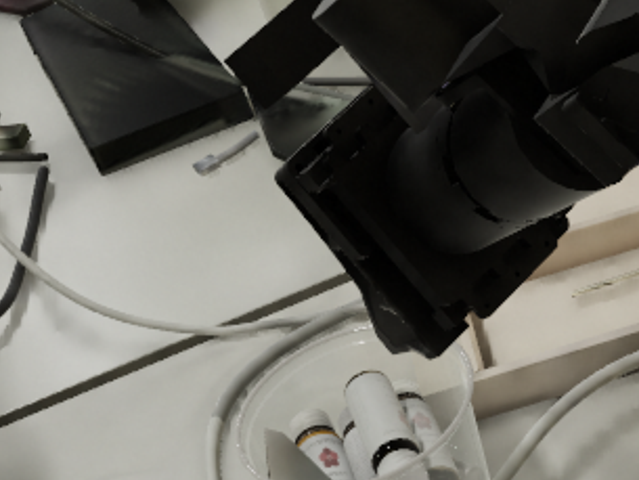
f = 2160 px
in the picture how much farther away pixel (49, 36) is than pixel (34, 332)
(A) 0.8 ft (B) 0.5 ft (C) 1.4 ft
A

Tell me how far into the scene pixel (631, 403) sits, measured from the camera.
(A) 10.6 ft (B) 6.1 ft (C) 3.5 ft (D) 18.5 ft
C

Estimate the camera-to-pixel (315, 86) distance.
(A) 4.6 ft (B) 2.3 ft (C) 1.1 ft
A

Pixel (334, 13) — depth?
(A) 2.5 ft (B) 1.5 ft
A

